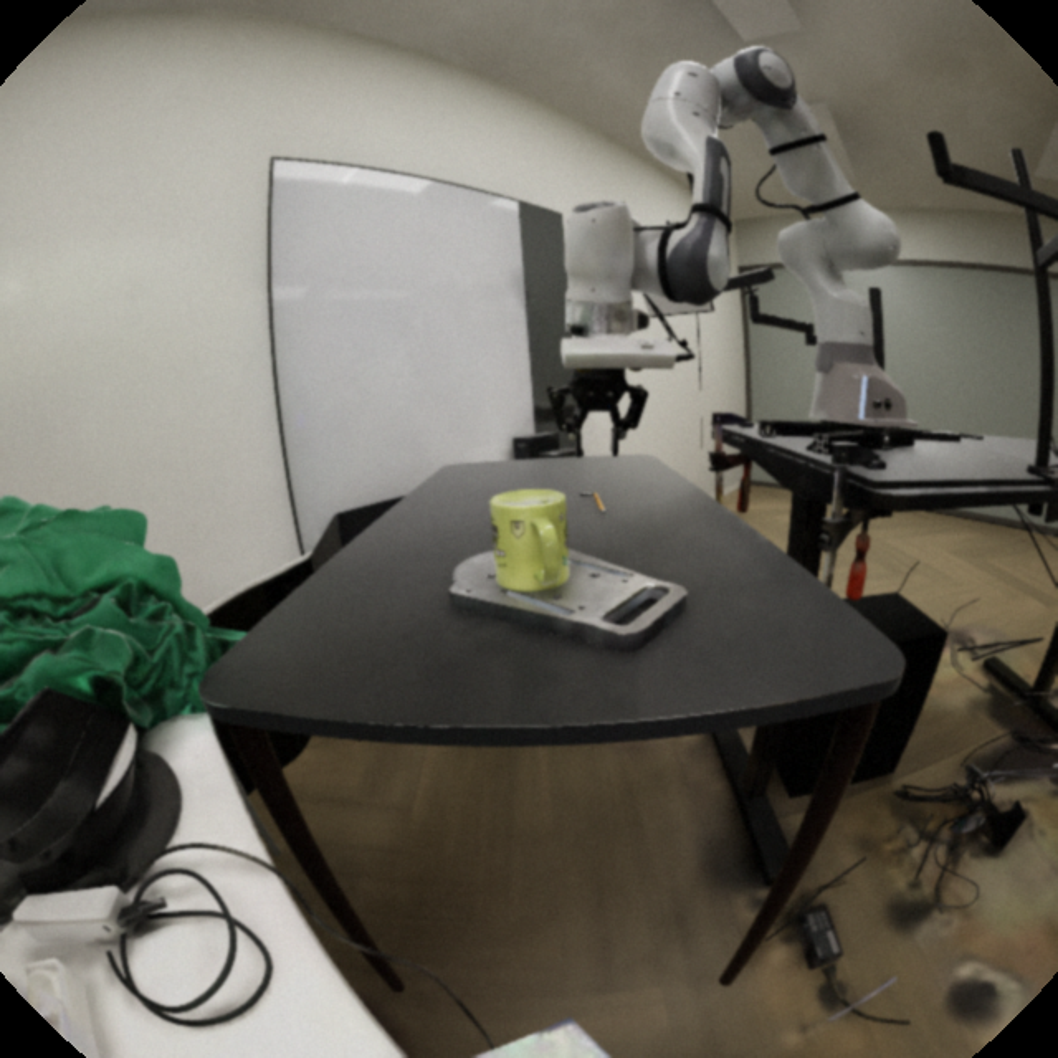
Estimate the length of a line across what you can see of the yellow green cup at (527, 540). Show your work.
True size: about 8.1 cm
Endpoints: (492, 542), (566, 538)
Size in pixels = sqrt((566 - 492)^2 + (542 - 538)^2) = 74 px
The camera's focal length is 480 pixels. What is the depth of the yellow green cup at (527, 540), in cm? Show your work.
Distance from the camera = focal length * true size / size in pixels = 480 * 8.1 / 74 = 52.5 cm
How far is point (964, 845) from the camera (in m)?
0.62
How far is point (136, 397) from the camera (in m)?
1.02
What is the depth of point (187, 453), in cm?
117.1
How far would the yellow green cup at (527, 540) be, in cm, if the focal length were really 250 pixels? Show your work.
Distance from the camera = focal length * true size / size in pixels = 250 * 8.1 / 74 = 27.4 cm
